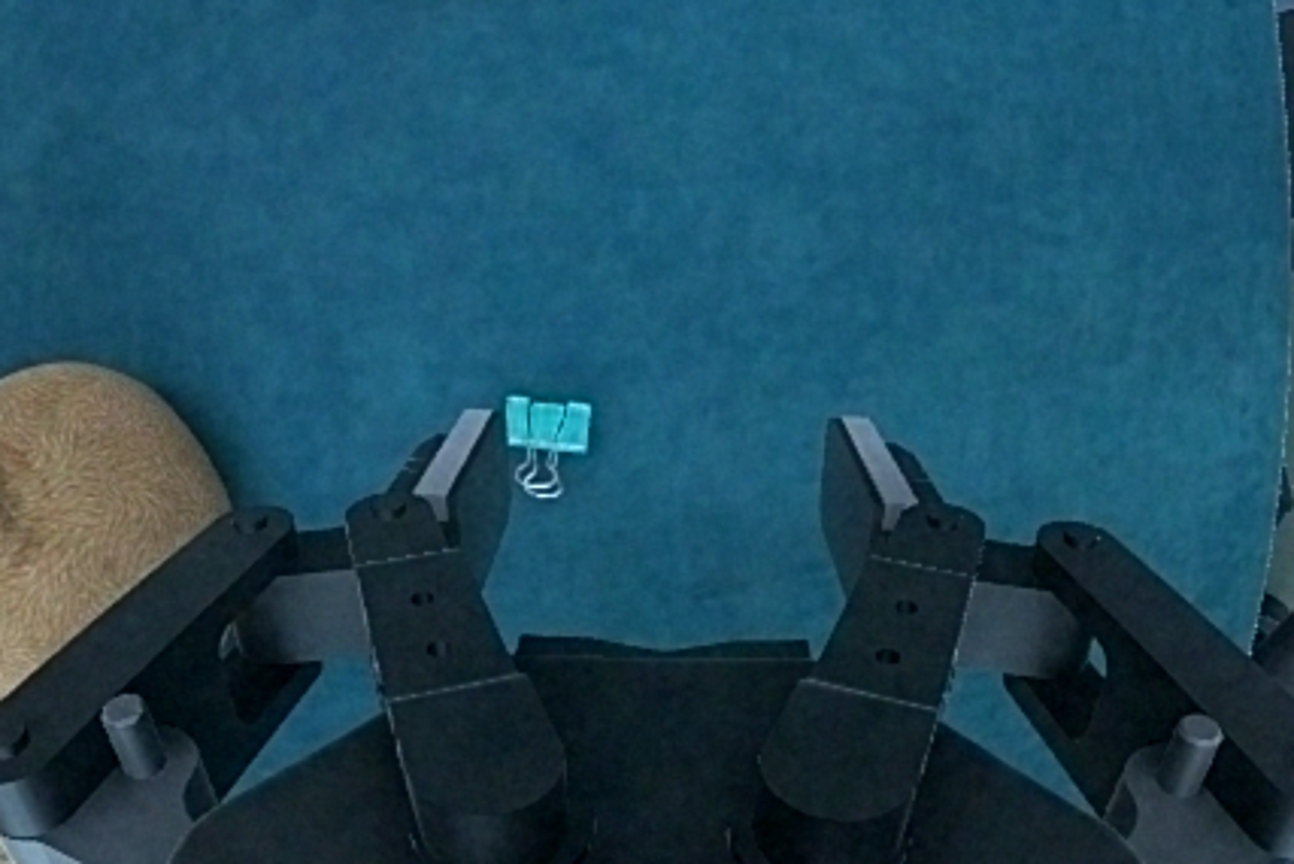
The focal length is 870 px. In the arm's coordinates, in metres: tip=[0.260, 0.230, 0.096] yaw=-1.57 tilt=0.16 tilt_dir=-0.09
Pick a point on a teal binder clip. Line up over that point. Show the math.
Teal binder clip: pixel (546, 419)
Going straight down, the gripper lands at: (661, 341)
Error right in the image ≈ -0.042 m
Error up in the image ≈ -0.029 m
Image right, in the arm's axes = (cos(yaw), sin(yaw)) = (cos(-1.57), sin(-1.57)) = (0.001, -1.000)
Image up, in the arm's axes = (-sin(yaw), cos(yaw)) = (1.000, 0.001)
Move = error right * image right + error up * image up = -0.042 * (0.001, -1.000) + (-0.029) * (1.000, 0.001) = (-0.029, 0.042) m
Goal = tip + move = (0.260, 0.230) + (-0.029, 0.042) = (0.231, 0.272) m
Length of the move = sqrt((-0.029)^2 + 0.042^2) = 0.051 m
Lined up before moving (within 0.02 m)? 0.051 >= 0.02, so no
